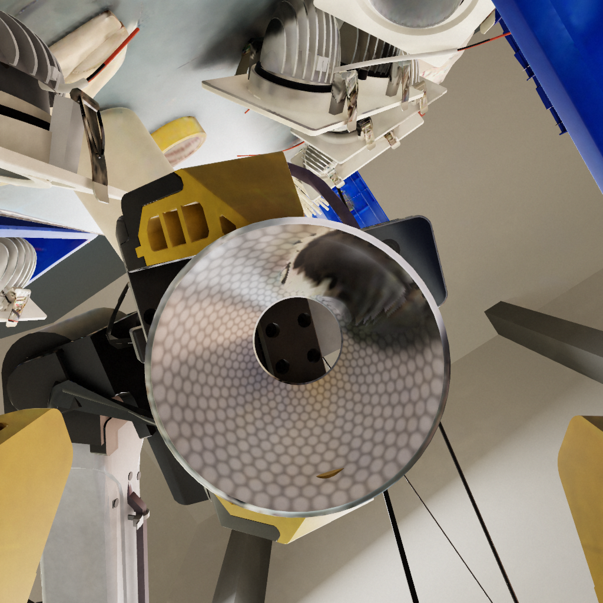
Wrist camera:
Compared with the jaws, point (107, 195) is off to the left.
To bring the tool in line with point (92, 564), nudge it left.
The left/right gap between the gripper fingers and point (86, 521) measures thirteen centimetres left.
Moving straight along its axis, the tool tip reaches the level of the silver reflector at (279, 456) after three centimetres.
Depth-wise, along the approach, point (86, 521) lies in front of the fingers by twelve centimetres.
